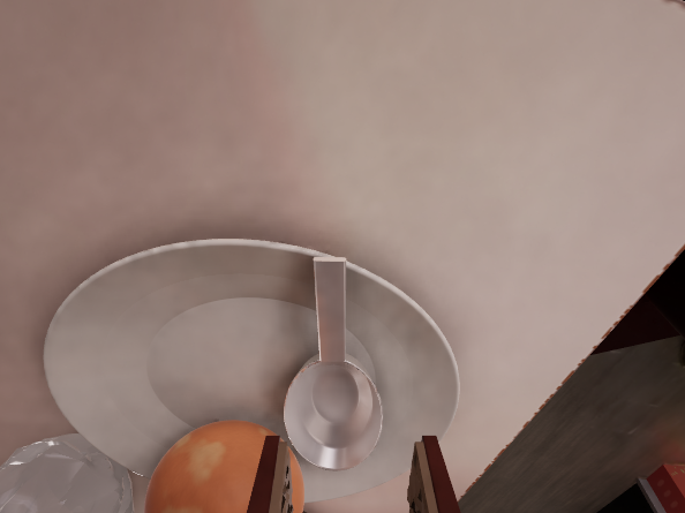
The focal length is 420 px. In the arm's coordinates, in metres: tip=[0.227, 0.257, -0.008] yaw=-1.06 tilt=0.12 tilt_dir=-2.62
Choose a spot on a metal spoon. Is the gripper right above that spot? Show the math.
Metal spoon: at (338, 390)
Spot straight below the gripper: (346, 293)
Offset right in the image ≈ -0.003 m
Offset up in the image ≈ -0.069 m
Image right, in the arm's axes = (cos(yaw), sin(yaw)) = (cos(-1.06), sin(-1.06)) = (0.489, -0.872)
Image up, in the arm's axes = (-sin(yaw), cos(yaw)) = (0.872, 0.489)
Move = offset right × image right + offset up × image up = -0.003 × (0.489, -0.872) + (-0.069) × (0.872, 0.489) = (-0.062, -0.031) m
New position = tip + move = (0.227, 0.257) + (-0.062, -0.031) = (0.165, 0.226) m
Length of the move = √((-0.062)² + (-0.031)²) = 0.069 m
Lined up (within 0.02 m)? 0.069 ≥ 0.02, so no
